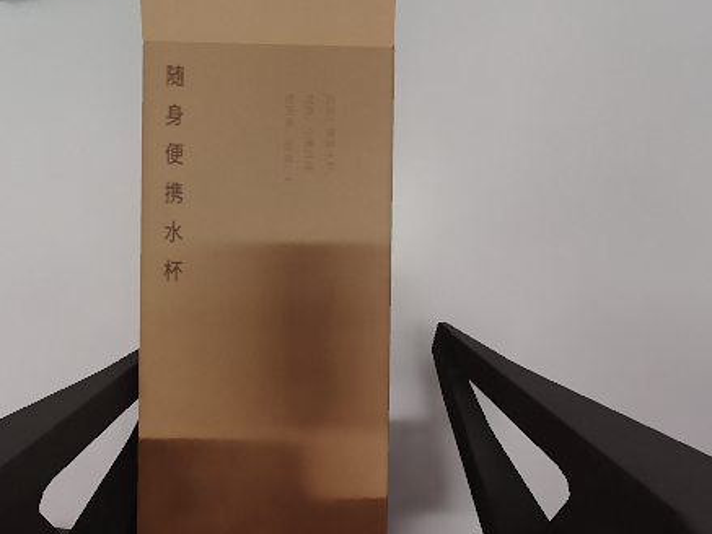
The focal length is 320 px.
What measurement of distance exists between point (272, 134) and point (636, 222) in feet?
0.551

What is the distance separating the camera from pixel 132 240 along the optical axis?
0.426ft

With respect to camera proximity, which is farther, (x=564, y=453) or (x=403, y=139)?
(x=403, y=139)

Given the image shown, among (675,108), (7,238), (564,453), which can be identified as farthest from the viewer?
(675,108)

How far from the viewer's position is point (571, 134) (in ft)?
0.510

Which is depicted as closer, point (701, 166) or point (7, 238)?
point (7, 238)

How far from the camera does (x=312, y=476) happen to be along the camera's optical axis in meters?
0.078

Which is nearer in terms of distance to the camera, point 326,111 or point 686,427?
point 326,111

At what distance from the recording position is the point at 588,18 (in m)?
0.156

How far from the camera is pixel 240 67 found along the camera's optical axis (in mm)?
75

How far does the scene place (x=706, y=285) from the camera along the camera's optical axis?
0.165m

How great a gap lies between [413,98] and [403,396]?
0.134 meters

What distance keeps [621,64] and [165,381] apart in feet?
0.722

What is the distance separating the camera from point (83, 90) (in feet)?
0.415

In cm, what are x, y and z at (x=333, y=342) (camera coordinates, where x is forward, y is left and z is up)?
(7.9, 0.7, -1.9)

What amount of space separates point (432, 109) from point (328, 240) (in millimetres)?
101

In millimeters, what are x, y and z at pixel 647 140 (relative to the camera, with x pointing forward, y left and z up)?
(160, -128, 57)

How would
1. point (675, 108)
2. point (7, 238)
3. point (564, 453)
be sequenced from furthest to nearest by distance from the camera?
point (675, 108) > point (7, 238) > point (564, 453)

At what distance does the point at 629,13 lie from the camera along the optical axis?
0.158 meters

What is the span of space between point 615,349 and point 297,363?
154 millimetres

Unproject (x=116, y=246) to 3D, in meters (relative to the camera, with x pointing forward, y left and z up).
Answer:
(0.129, 0.108, 0.009)

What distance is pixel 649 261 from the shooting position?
16.1cm

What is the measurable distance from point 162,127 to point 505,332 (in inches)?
6.01
